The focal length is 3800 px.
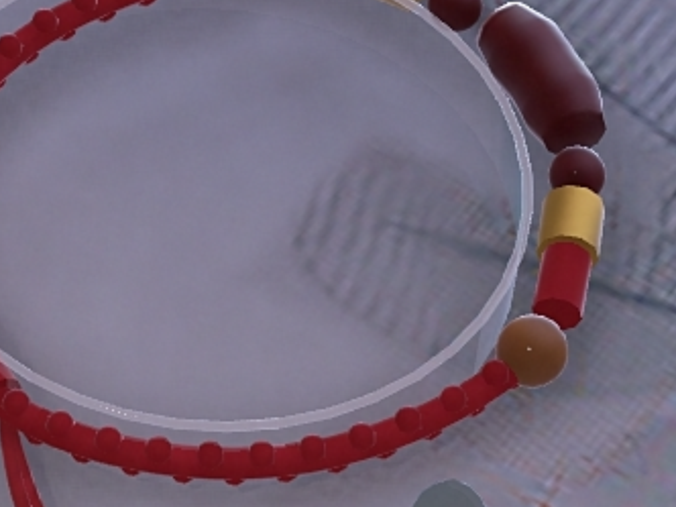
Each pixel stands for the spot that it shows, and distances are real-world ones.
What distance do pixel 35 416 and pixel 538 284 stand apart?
47mm

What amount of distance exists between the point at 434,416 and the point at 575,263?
0.065 ft

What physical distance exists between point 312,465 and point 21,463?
26 mm

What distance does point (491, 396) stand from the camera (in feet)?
1.111

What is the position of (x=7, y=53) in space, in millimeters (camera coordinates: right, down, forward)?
(-31, -19, 358)

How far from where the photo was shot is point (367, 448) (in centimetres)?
33.5

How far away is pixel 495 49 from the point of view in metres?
0.358

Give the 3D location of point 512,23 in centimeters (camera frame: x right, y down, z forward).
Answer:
(1.6, -2.2, 35.8)

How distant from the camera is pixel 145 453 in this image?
333mm

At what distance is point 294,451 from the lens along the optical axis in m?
0.334

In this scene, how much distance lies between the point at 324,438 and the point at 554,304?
0.081ft

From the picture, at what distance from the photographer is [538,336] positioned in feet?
1.109

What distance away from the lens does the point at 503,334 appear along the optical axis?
1.114 ft

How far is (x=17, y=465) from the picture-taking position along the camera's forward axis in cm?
33.3
